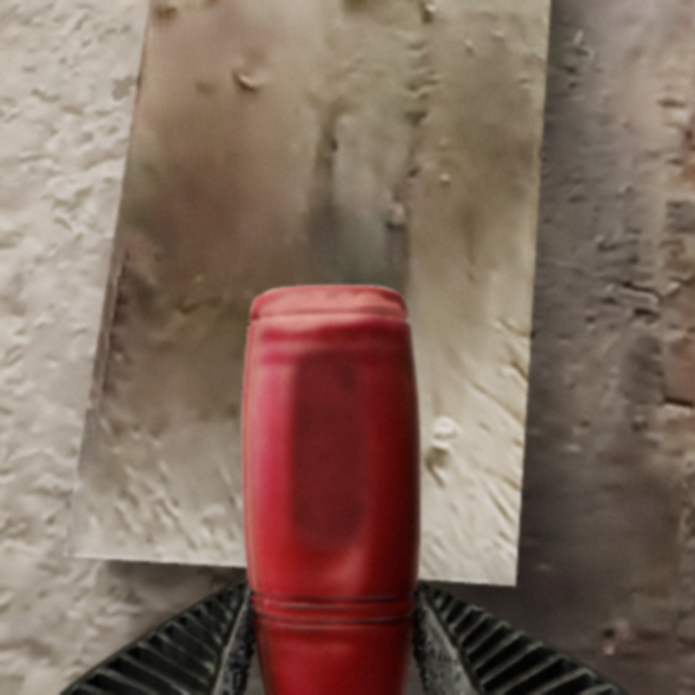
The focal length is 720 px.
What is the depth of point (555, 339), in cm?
23.2
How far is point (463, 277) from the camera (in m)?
0.201
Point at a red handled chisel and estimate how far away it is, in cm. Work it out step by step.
Pixel: (337, 589)
Endpoints: (243, 489), (420, 489)
Size in pixels = 420 - 243 = 177 px
Physical size ~ 3.5 cm
Distance = focal length * physical size / size in pixels = 720 * 3.5 / 177 = 14.2 cm
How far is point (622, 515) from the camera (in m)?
0.223
